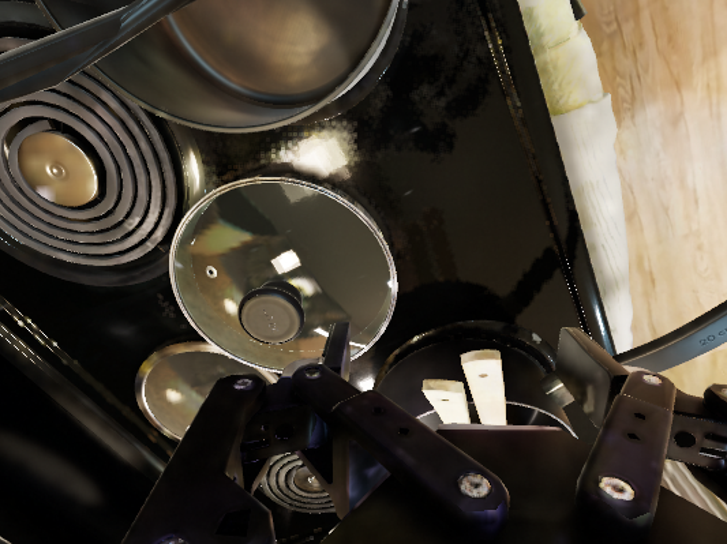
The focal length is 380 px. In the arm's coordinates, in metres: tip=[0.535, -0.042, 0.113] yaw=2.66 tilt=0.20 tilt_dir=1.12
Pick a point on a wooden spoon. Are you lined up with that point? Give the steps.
Wooden spoon: at (450, 409)
Going straight down, the gripper lands at: (415, 201)
Error right in the picture ≈ 0.023 m
Error up in the picture ≈ -0.121 m
Picture right, in the arm's axes = (cos(yaw), sin(yaw)) = (cos(2.66), sin(2.66)) = (-0.886, 0.463)
Picture up, in the arm's axes = (-sin(yaw), cos(yaw)) = (-0.463, -0.886)
Move = error right × picture right + error up × picture up = 0.023 × (-0.886, 0.463) + (-0.121) × (-0.463, -0.886) = (0.036, 0.118) m
New position = tip + move = (0.535, -0.042) + (0.036, 0.118) = (0.571, 0.076) m
Distance to move = √(0.036² + 0.118²) = 0.123 m
Lined up (within 0.02 m)? 0.123 ≥ 0.02, so no
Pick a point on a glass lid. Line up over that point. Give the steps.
Glass lid: at (304, 274)
Going straight down, the gripper lands at: (415, 201)
Error right in the picture ≈ -0.096 m
Error up in the picture ≈ -0.050 m
Picture right, in the arm's axes = (cos(yaw), sin(yaw)) = (cos(2.66), sin(2.66)) = (-0.886, 0.463)
Picture up, in the arm's axes = (-sin(yaw), cos(yaw)) = (-0.463, -0.886)
Move = error right × picture right + error up × picture up = -0.096 × (-0.886, 0.463) + (-0.050) × (-0.463, -0.886) = (0.108, 0.000) m
New position = tip + move = (0.535, -0.042) + (0.108, 0.000) = (0.643, -0.042) m
Distance to move = √(0.108² + 0.000²) = 0.108 m
Lined up to begin with (within 0.02 m)? 0.108 ≥ 0.02, so no
